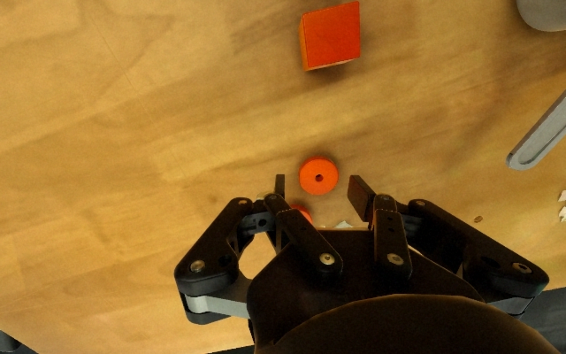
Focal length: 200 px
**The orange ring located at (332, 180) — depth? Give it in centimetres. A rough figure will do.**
18

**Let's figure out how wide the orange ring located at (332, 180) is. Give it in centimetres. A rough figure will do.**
4

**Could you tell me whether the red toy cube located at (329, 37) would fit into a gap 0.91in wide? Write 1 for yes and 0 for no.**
0

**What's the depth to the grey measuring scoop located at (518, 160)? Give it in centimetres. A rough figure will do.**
13

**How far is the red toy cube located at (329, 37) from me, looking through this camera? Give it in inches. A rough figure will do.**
5

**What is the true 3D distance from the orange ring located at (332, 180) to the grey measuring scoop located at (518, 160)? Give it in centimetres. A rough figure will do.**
12

